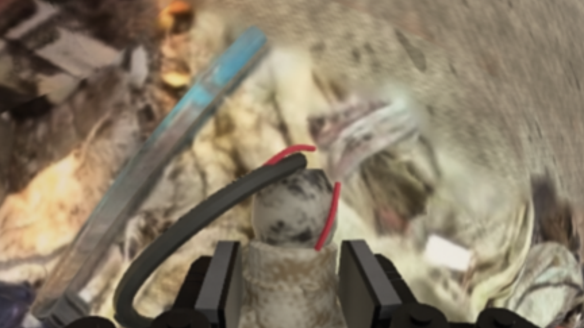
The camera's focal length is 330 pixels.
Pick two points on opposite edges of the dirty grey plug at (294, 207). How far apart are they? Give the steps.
True size ~ 2.6 cm
Opposite edges: (252, 205), (337, 211)
Size in pixels = sqrt((337 - 252)**2 + (211 - 205)**2) = 85 px
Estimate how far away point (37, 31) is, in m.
0.117
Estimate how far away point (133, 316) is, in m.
0.082
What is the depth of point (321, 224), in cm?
9.3
